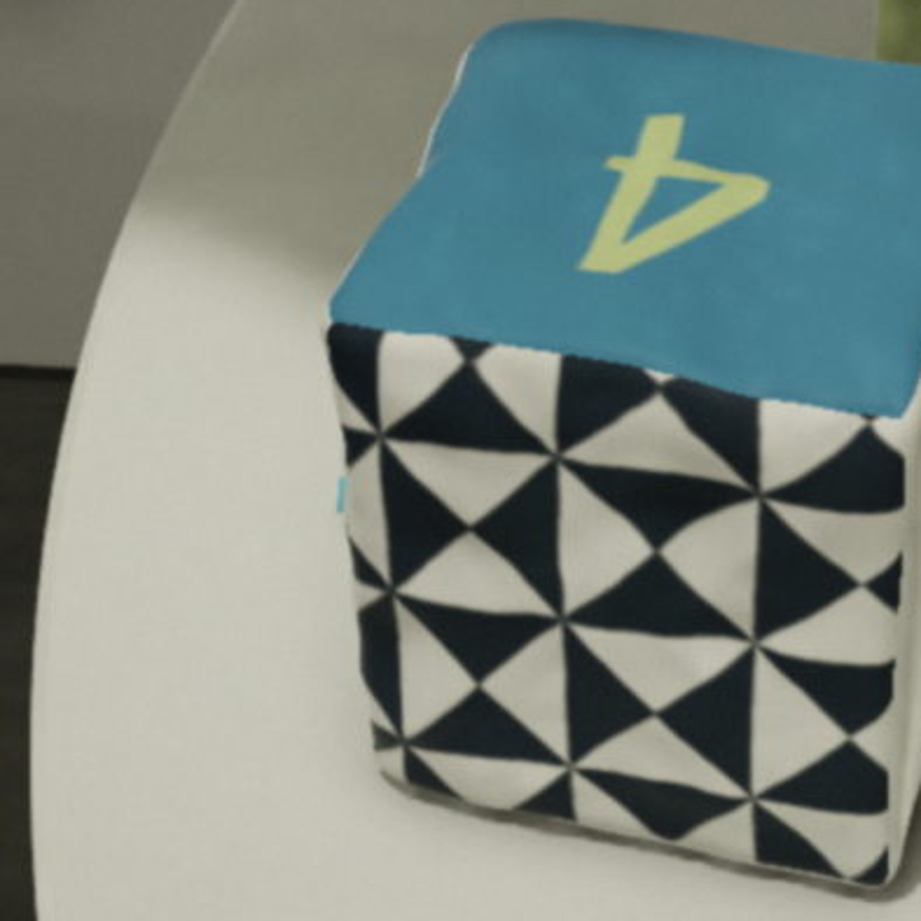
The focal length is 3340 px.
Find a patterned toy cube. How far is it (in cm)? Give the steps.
Position in the image: (585, 485)
Edges: (611, 831), (713, 35)
Apparent span = √((713 − 611)² + (831 − 35)²) = 803 px
Actual span ≈ 10.9 cm
Distance from the camera = focal length × actual span ÷ apparent span = 3340 × 10.9 ÷ 803 = 45.3 cm
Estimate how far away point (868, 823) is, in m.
0.44
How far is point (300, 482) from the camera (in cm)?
51.7
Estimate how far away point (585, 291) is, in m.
0.42
